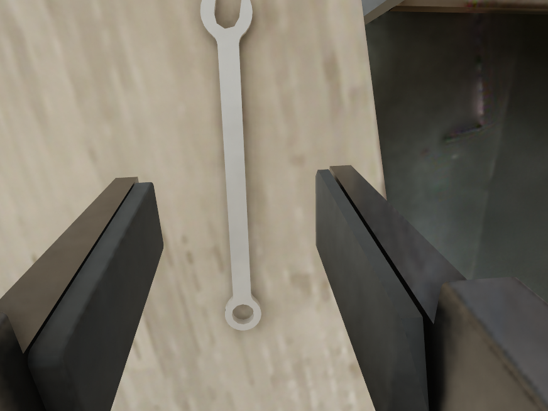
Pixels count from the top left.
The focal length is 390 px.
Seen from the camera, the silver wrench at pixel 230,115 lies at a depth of 13.7 centimetres.
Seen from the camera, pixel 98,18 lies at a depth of 13.0 centimetres.
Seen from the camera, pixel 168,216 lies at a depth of 14.9 centimetres.
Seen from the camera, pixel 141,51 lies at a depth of 13.4 centimetres.
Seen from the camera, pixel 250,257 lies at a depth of 15.6 centimetres.
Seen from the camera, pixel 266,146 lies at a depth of 14.5 centimetres.
